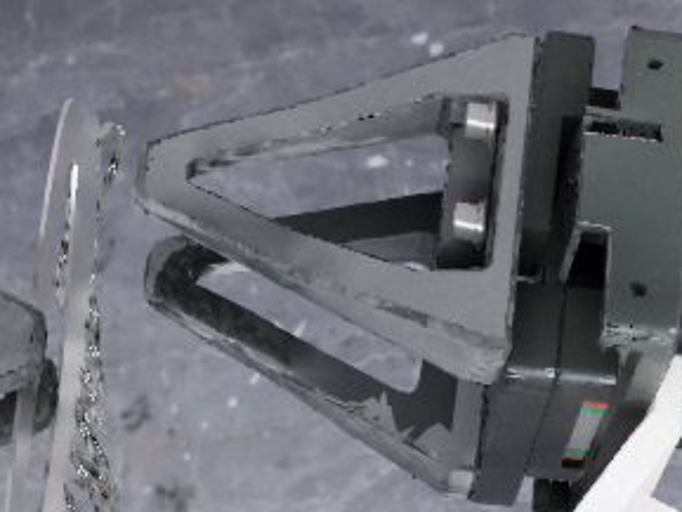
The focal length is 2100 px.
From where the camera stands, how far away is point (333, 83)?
2.535ft

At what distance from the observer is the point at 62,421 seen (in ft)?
1.507

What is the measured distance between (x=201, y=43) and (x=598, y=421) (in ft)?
1.347

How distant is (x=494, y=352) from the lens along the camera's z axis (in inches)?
14.49

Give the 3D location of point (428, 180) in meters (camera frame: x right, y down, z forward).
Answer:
(0.032, -0.027, 0.759)

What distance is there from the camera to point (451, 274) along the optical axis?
1.223 ft

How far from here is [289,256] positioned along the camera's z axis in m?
0.385

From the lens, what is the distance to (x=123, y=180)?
751mm

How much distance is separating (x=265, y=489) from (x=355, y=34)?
0.180m

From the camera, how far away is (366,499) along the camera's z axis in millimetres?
709

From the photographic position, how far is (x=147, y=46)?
774mm

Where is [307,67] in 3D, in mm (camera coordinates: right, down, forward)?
(-12, -69, 775)

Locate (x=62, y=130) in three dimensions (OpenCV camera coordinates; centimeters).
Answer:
(-5.6, -2.5, 42.8)

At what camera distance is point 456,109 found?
1.296 ft
